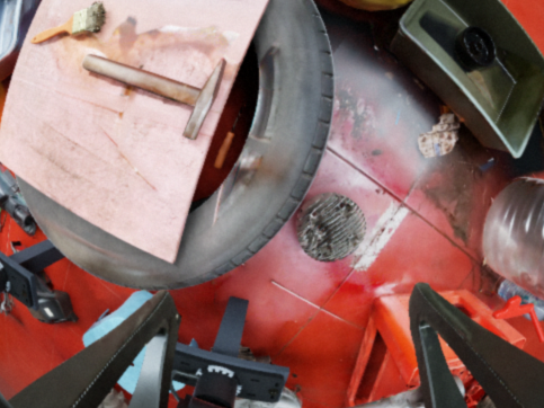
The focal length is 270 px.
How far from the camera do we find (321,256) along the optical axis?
0.519 m

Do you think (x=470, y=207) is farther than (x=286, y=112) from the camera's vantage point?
Yes

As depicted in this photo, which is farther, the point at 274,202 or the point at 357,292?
the point at 357,292

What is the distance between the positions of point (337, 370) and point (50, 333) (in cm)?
98.0

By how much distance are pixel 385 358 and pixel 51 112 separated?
763 millimetres

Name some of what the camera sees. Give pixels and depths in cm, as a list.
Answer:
- large car tyre (206,256): 35.5 cm
- hammer (122,71): 28.4 cm
- green plastic tub (428,27): 45.4 cm

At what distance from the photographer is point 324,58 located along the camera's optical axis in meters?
0.300

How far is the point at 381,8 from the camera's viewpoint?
0.393 metres

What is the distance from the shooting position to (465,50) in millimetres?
421

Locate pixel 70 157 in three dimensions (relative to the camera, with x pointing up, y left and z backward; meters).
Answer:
(0.061, 0.301, -0.328)

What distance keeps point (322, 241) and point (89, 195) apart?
1.326 feet

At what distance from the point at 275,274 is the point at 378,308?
9.60 inches

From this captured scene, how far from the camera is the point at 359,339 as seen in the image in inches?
24.45

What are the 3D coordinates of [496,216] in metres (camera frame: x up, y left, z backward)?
(-0.044, -0.517, -0.488)

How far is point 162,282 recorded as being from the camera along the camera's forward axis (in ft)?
1.212

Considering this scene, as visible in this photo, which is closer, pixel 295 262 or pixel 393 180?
pixel 393 180

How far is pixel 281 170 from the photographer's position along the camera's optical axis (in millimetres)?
327

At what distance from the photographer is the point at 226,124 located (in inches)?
20.76
